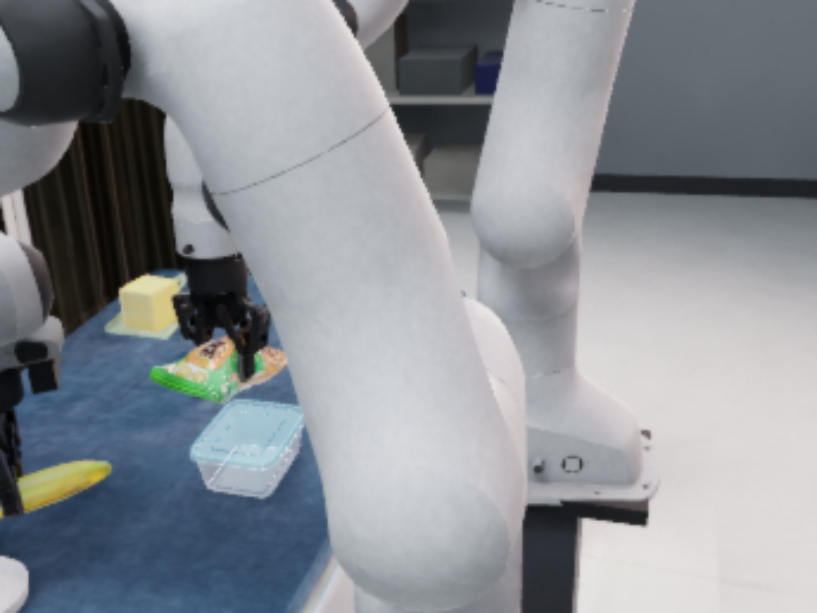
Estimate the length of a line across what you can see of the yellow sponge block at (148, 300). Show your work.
Real size ~ 9.3 cm
Opposite edges: (148, 276), (148, 329)
Size in the image = 329 - 276 = 53 px
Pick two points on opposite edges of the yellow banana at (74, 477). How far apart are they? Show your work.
Real size ~ 10.5 cm
Opposite edges: (21, 495), (111, 465)
Size in the image = sqrt((111 - 21)**2 + (495 - 465)**2) = 95 px
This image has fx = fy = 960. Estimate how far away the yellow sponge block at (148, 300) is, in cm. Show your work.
Depth = focal length * real size / size in the image = 960 * 9.3 / 53 = 168.5 cm
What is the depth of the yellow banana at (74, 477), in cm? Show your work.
Depth = focal length * real size / size in the image = 960 * 10.5 / 95 = 106.1 cm
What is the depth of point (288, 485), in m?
1.16
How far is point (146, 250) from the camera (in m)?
1.85
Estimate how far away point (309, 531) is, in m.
1.07
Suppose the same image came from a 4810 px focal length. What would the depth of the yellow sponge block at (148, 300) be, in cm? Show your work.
Depth = focal length * real size / size in the image = 4810 * 9.3 / 53 = 844.0 cm
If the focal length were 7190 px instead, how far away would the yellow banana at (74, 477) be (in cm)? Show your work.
Depth = focal length * real size / size in the image = 7190 * 10.5 / 95 = 794.7 cm
